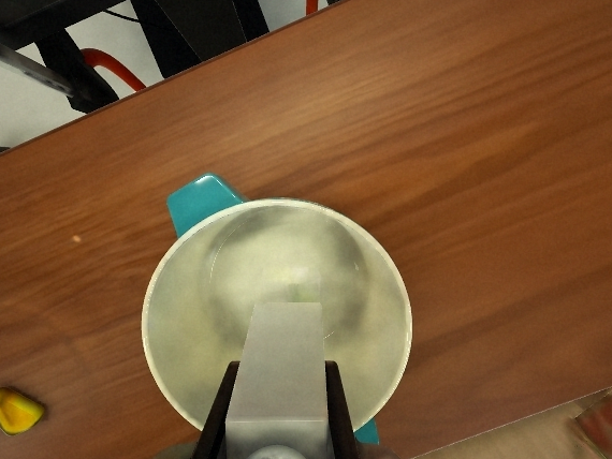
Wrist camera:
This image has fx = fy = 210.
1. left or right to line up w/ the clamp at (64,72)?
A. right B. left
B.
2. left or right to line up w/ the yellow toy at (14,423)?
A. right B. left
B.
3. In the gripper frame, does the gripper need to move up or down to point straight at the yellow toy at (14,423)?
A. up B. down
B.
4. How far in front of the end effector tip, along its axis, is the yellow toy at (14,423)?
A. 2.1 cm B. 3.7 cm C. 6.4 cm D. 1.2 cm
C.
